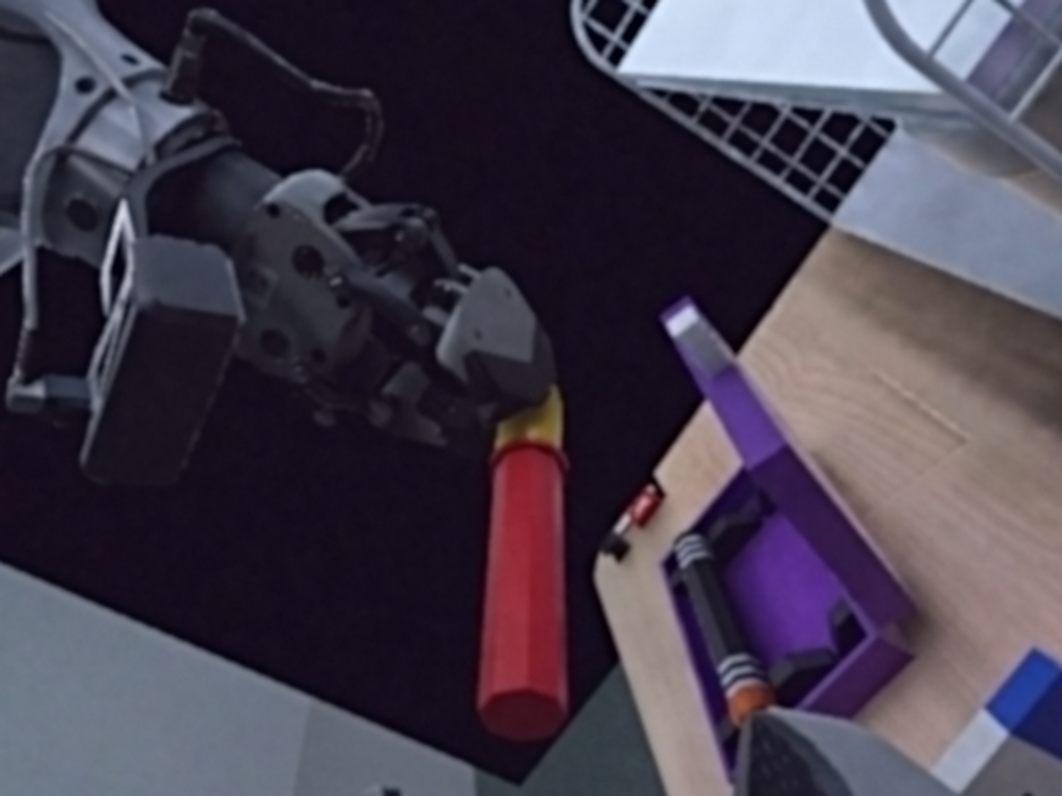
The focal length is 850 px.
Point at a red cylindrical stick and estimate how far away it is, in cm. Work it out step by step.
Location: (537, 569)
Endpoints: (487, 588), (563, 588)
Size in the image = 563 - 487 = 76 px
Physical size ≈ 2.3 cm
Depth = focal length × physical size / size in the image = 850 × 2.3 / 76 = 25.7 cm
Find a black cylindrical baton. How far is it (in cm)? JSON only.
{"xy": [693, 549], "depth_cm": 52.7}
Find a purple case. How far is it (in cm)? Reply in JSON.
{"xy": [783, 537], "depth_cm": 49.9}
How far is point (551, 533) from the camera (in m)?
0.268
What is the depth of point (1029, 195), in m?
0.296
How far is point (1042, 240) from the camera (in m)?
0.413
